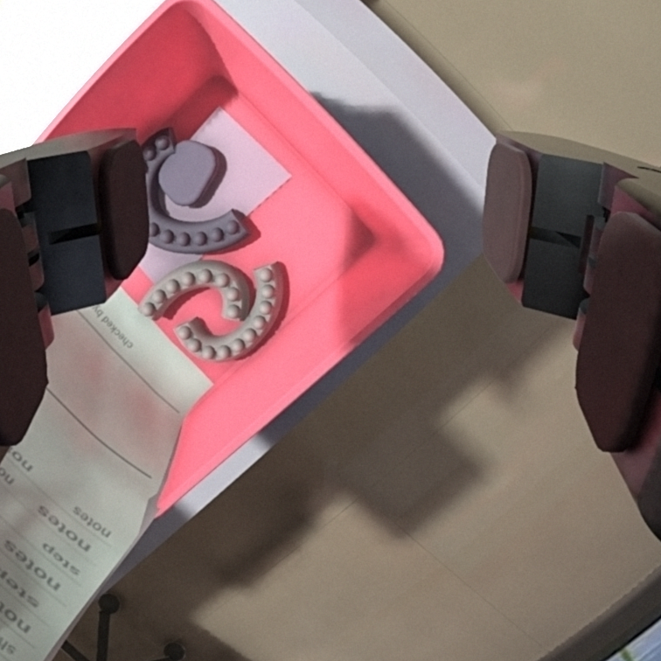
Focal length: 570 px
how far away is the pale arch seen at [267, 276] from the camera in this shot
Approximately 27.2 centimeters.

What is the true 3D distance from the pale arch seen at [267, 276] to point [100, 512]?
Approximately 13.3 centimeters.

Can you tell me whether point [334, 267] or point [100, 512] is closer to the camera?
Point [100, 512].

